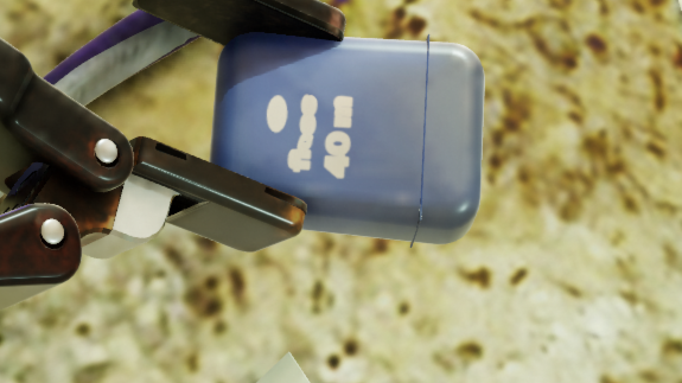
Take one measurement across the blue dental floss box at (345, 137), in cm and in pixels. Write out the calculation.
Real span ≈ 5.2 cm
Edge pixels: (211, 133), (482, 143)
Span in the image = √((482 - 211)² + (143 - 133)²) = 271 px
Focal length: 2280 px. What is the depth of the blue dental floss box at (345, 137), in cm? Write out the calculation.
Distance = focal length · real span / span in the image = 2280 · 5.2 / 271 = 43.7 cm
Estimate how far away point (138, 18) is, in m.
0.547
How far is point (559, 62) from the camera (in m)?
0.552
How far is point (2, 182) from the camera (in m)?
0.419
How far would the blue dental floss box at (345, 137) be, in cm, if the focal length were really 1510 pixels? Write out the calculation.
Distance = focal length · real span / span in the image = 1510 · 5.2 / 271 = 29.0 cm
